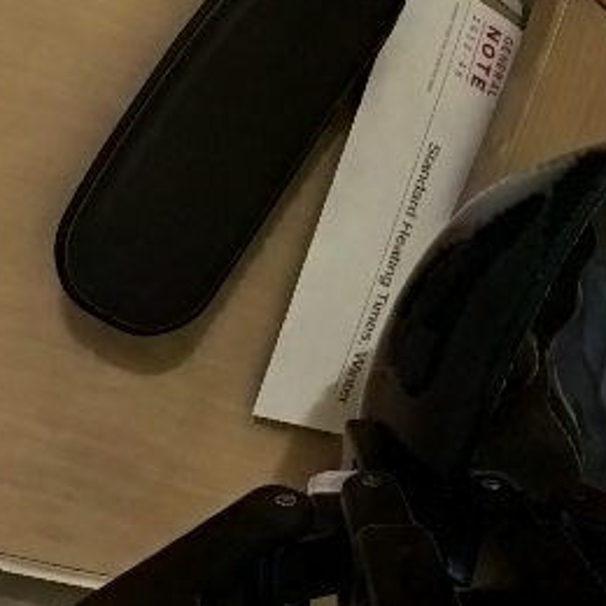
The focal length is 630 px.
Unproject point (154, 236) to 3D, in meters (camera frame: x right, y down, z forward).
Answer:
(-0.049, -0.023, 0.206)

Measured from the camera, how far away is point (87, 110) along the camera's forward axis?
22.4cm

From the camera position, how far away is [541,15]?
0.262 m

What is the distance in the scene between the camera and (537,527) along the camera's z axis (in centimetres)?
9.6

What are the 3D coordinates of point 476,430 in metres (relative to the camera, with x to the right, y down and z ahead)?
(0.035, 0.025, 0.122)

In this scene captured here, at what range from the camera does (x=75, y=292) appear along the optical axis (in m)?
0.211

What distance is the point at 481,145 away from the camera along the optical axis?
272 mm

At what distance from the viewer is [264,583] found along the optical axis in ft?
0.362

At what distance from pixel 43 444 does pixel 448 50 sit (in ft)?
0.808

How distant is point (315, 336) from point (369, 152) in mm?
82

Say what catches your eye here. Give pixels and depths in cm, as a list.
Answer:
- black glasses case [152, 201]: 20.4 cm

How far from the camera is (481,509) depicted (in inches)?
4.37

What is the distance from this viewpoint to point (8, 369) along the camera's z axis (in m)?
0.230

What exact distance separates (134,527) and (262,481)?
0.209 ft

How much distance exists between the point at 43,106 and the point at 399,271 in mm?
165
